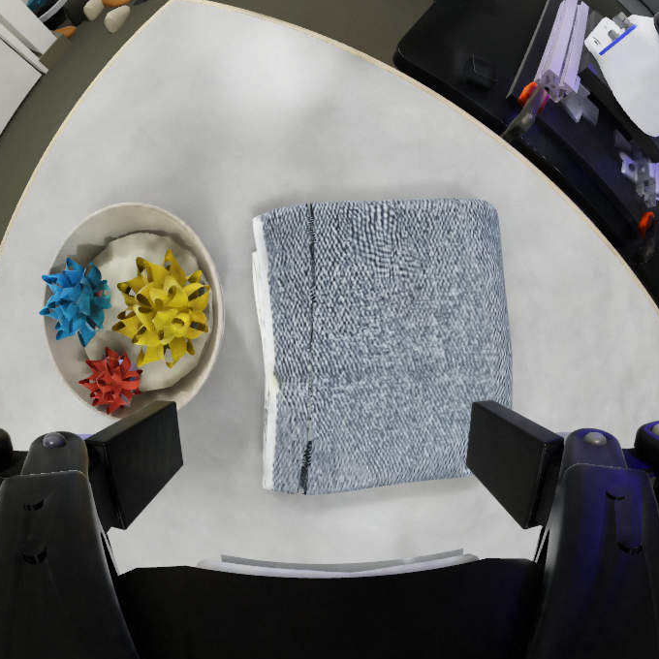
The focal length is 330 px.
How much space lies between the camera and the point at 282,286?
0.797 ft

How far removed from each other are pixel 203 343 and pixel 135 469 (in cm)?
16.9

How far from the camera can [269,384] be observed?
0.253m

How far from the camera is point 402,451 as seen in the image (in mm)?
248

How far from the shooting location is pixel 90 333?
19.2 centimetres

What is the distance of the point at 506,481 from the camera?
0.220 feet

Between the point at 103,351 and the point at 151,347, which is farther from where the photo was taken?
the point at 103,351

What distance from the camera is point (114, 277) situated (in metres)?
0.213

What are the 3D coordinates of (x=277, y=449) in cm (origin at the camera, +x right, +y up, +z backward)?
(-3.9, -9.2, -24.1)

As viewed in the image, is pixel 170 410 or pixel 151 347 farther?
pixel 151 347

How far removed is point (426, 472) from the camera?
0.247 meters

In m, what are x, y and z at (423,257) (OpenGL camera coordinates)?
(0.070, 0.054, -0.238)

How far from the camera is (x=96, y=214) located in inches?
7.17

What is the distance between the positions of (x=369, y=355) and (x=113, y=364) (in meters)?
0.186

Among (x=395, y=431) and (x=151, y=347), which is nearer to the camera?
(x=151, y=347)

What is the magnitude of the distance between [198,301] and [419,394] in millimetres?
178

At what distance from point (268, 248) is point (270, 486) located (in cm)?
18.3

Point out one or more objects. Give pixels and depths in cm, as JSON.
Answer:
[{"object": "blue gift bow", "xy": [86, 311], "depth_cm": 17.7}, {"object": "yellow gift bow", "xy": [150, 317], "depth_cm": 18.3}, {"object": "red gift bow", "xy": [116, 379], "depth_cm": 18.9}, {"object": "folded gray blue towel", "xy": [386, 275], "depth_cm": 24.1}]
